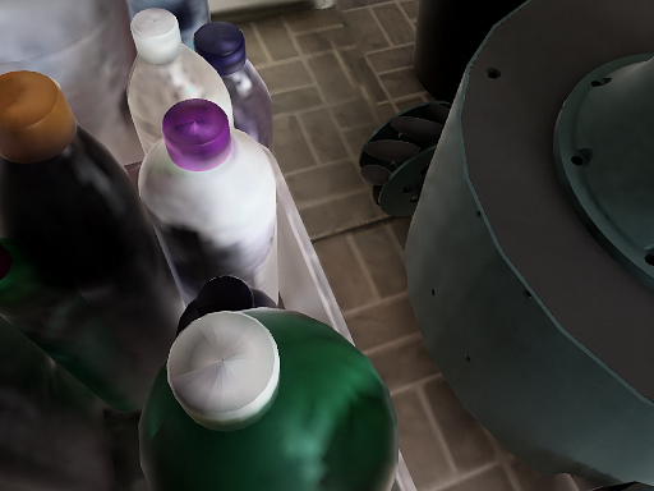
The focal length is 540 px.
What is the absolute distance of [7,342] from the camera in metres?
0.314

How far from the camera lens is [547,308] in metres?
0.348

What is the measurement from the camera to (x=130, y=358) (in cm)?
40.6

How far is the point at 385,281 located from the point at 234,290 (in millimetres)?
350

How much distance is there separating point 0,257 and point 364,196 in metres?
0.507

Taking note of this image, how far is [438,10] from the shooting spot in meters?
0.691

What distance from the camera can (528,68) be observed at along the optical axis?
45.8 cm

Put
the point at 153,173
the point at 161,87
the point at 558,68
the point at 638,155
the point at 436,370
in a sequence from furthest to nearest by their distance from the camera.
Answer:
1. the point at 436,370
2. the point at 558,68
3. the point at 161,87
4. the point at 638,155
5. the point at 153,173

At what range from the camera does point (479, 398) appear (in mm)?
485

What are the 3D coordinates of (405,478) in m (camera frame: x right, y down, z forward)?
(0.046, 0.137, 0.318)

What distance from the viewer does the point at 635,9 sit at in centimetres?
50.8

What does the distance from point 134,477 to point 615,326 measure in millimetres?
395

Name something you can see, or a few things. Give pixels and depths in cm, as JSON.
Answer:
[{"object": "bottle", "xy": [26, 280], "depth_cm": 27.2}]

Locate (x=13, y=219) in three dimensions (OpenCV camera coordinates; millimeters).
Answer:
(-160, -13, 278)

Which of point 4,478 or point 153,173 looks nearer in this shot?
point 4,478

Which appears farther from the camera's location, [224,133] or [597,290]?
[597,290]

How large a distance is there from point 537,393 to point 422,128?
294 millimetres

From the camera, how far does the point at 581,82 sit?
440mm
